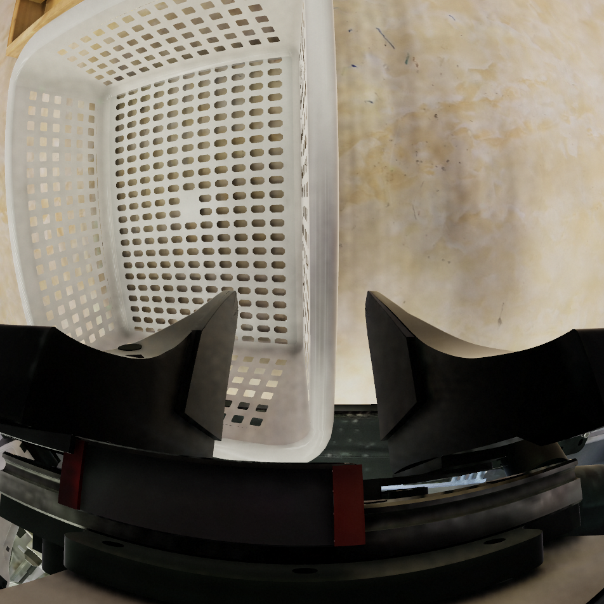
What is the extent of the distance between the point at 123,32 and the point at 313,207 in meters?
0.315

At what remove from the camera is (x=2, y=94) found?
0.840 ft

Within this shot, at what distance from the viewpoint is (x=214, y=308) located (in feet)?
0.377

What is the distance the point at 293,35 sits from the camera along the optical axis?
18.1 centimetres

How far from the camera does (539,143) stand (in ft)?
0.642

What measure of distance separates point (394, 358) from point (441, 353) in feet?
0.105

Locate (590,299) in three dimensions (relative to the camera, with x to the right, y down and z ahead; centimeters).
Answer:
(28.0, -0.2, 22.5)

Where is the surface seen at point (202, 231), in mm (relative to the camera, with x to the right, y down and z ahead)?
(-87, -62, 267)

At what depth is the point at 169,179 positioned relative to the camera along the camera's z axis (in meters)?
0.257

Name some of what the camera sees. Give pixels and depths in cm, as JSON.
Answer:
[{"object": "white plastic basket", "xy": [280, 440], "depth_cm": 20.3}]

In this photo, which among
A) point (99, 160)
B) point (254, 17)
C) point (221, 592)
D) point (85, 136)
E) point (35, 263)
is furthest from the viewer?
point (99, 160)

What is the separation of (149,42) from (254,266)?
21.4 centimetres

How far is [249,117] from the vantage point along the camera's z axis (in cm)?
23.0

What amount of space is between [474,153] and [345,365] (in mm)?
215

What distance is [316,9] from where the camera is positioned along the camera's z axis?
11.2cm

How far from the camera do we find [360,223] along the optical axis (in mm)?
248

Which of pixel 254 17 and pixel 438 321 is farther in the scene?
pixel 438 321

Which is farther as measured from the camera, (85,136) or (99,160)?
(99,160)
